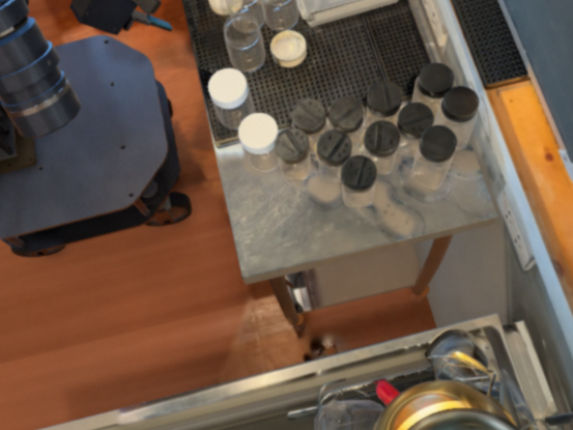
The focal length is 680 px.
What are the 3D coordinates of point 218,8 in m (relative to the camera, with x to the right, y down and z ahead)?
(-0.122, -0.366, 1.200)

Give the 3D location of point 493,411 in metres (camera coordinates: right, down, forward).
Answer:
(0.258, 0.246, 0.864)

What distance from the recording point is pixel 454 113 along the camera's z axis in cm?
99.7

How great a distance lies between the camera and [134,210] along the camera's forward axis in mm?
1864

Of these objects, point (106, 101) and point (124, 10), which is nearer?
point (124, 10)

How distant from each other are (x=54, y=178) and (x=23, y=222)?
0.138 metres

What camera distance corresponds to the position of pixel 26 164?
1.763 metres

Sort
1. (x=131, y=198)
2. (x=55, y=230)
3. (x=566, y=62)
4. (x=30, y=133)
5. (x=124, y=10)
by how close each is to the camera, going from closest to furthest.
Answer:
(x=30, y=133), (x=566, y=62), (x=124, y=10), (x=131, y=198), (x=55, y=230)

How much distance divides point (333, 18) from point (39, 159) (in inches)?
38.26

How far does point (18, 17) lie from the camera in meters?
0.655

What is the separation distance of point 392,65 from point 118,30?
1.496ft

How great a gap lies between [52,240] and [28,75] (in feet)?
4.146

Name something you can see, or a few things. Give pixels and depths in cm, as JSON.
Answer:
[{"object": "clear jar", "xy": [241, 45], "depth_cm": 109.6}]

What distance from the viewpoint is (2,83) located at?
671mm

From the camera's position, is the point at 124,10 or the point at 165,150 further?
the point at 165,150

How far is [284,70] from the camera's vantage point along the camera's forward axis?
1178 mm

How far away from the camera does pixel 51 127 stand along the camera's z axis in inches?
28.01

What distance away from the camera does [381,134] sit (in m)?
1.029
